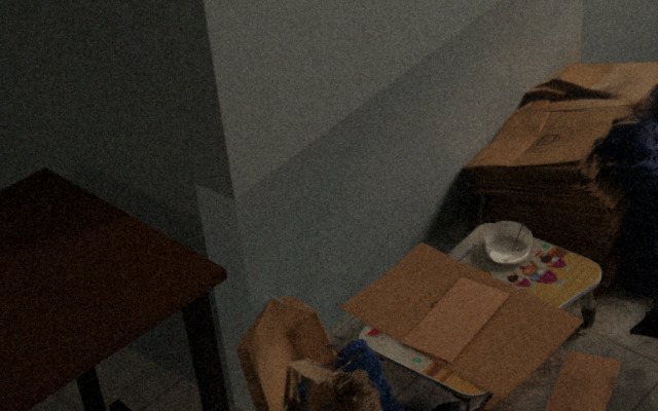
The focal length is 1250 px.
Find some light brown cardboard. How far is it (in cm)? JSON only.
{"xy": [471, 295], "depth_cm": 301.5}
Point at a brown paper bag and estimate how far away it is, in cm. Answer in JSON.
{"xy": [429, 276], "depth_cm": 310.1}
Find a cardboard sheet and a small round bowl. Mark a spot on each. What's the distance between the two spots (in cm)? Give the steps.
Cardboard sheet: pixel (573, 384), depth ≈ 307.8 cm
Small round bowl: pixel (499, 233), depth ≈ 319.5 cm
Offset across the image ≈ 40.7 cm
Depth offset = 319.5 - 307.8 = 11.7 cm
Distance = √(offset across the image² + depth offset²) = √(40.7² + 11.7²) = 42.3 cm
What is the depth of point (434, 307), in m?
2.996
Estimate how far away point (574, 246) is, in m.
3.313
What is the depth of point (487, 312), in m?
2.959
